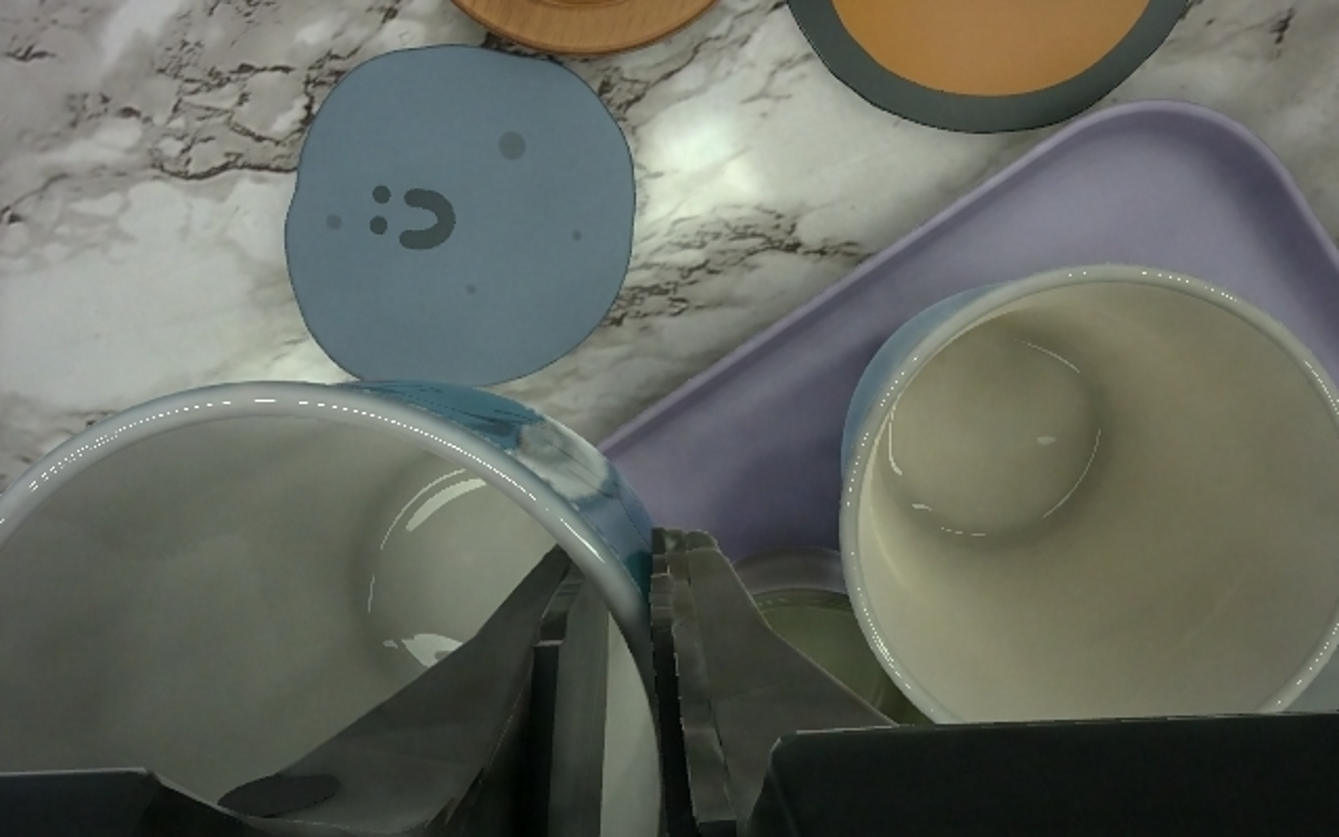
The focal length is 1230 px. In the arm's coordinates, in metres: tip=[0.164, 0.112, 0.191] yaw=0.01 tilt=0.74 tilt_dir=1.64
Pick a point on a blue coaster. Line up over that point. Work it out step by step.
Blue coaster: at (501, 279)
Where the gripper would land: (700, 385)
Offset right in the image ~ -0.048 m
Offset up in the image ~ 0.027 m
Image right, in the arm's axes = (cos(yaw), sin(yaw)) = (cos(0.01), sin(0.01)) = (1.000, 0.010)
Image up, in the arm's axes = (-sin(yaw), cos(yaw)) = (-0.010, 1.000)
Move = offset right * image right + offset up * image up = -0.048 * (1.000, 0.010) + 0.027 * (-0.010, 1.000) = (-0.048, 0.027) m
Target = tip + move = (0.164, 0.112) + (-0.048, 0.027) = (0.116, 0.139) m
Distance to move = sqrt((-0.048)**2 + 0.027**2) = 0.055 m
Lined up before the move (within 0.02 m)? 0.055 >= 0.02, so no
